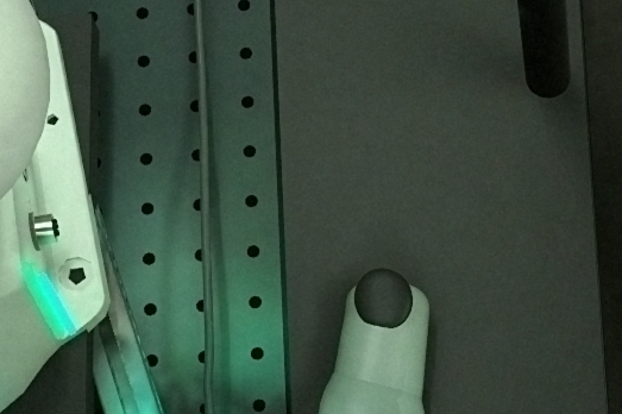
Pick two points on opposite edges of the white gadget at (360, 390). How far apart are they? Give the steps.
True size ~ 4.5 cm
Opposite edges: (324, 390), (422, 391)
Size in pixels = sqrt((422 - 324)**2 + (391 - 390)**2) = 98 px
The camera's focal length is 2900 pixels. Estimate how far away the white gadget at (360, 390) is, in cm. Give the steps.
Depth = focal length * true size / size in pixels = 2900 * 4.5 / 98 = 133.2 cm
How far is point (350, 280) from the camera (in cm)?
139.7
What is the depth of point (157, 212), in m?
1.41
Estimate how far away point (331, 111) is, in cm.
142.2
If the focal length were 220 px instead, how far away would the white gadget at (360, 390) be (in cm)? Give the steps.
Depth = focal length * true size / size in pixels = 220 * 4.5 / 98 = 10.1 cm
